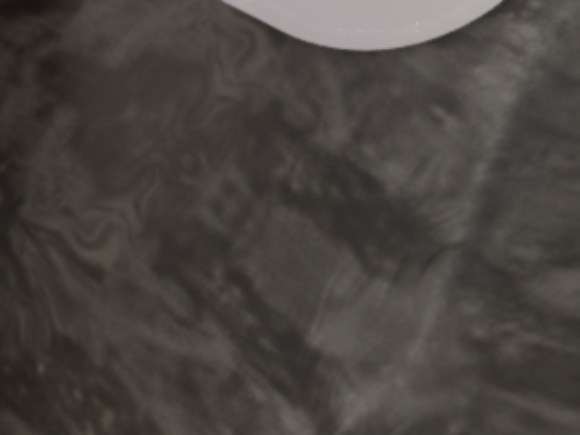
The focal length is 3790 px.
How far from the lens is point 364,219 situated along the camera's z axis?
2.537 feet

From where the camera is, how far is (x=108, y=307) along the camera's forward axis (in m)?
0.789

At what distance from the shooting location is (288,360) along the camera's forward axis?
77.1 cm

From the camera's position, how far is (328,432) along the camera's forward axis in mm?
763

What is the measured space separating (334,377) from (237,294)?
0.029 meters

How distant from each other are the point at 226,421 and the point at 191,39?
8.4 cm

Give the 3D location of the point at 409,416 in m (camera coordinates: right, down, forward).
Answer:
(0.024, 0.040, 0.758)

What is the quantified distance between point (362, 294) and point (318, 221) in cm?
1.9

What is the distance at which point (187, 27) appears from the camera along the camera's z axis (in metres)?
0.801

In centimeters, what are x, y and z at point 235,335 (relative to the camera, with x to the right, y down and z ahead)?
(-1.1, 2.4, 77.7)

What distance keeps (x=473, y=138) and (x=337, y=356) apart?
52mm

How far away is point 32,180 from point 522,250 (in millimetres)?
112

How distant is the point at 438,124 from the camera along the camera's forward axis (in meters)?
0.773

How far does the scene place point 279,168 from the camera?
78.4 cm

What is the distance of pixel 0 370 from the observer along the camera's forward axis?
0.794 m

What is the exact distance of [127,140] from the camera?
798 millimetres

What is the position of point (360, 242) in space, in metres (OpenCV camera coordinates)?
(0.014, 0.005, 0.772)

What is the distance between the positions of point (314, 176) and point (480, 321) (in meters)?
0.049
